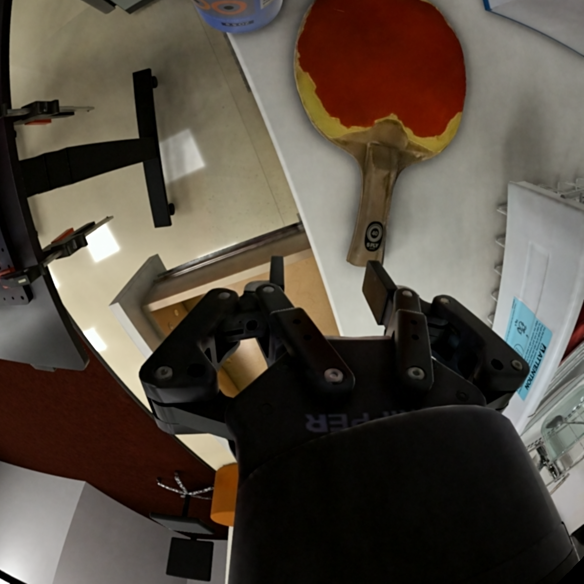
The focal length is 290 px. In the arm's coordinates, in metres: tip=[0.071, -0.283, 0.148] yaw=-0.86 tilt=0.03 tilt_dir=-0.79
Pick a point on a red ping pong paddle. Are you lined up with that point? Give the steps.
Red ping pong paddle: at (354, 69)
Where the gripper would land: (307, 228)
Error right in the image ≈ 0.025 m
Error up in the image ≈ 0.135 m
Image right, in the arm's axes = (cos(yaw), sin(yaw)) = (cos(-0.86), sin(-0.86)) = (0.652, -0.758)
Image up, in the arm's axes = (-sin(yaw), cos(yaw)) = (0.758, 0.652)
Move = error right · image right + error up · image up = 0.025 · (0.652, -0.758) + 0.135 · (0.758, 0.652) = (0.119, 0.069) m
Target = tip + move = (0.071, -0.283) + (0.119, 0.069) = (0.190, -0.214) m
Length of the move = √(0.119² + 0.069²) = 0.138 m
Lined up (within 0.02 m)? 0.138 ≥ 0.02, so no
